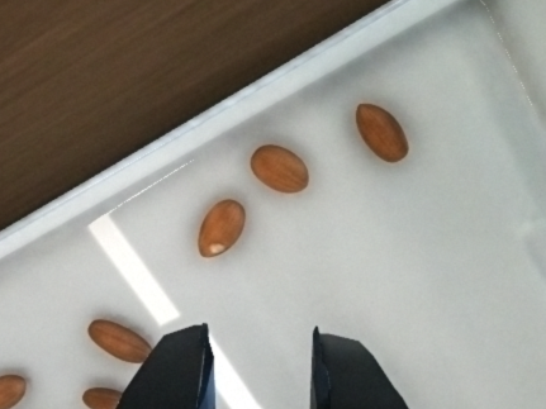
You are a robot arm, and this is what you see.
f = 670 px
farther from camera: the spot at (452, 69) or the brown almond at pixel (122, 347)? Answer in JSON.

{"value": "brown almond at pixel (122, 347)"}

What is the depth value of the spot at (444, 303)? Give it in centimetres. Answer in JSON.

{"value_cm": 21.9}

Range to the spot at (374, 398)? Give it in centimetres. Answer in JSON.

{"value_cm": 13.0}

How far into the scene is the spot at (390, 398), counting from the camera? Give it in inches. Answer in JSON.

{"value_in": 5.1}

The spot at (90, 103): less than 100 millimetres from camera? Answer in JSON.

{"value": false}

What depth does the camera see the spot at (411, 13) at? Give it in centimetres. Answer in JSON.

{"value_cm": 16.6}

